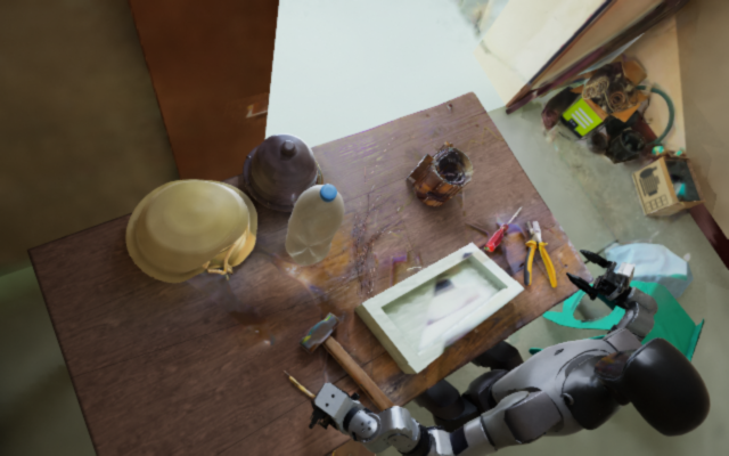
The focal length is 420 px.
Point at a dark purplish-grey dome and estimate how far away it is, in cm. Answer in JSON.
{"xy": [281, 157], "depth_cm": 95.1}
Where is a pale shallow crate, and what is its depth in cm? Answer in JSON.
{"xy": [465, 296], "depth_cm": 107.8}
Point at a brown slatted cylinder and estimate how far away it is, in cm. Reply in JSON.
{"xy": [437, 181], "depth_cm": 108.2}
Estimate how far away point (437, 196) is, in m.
1.116
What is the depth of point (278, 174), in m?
0.958
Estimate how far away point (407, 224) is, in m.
1.156
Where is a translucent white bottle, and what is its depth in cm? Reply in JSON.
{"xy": [312, 218], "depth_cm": 79.4}
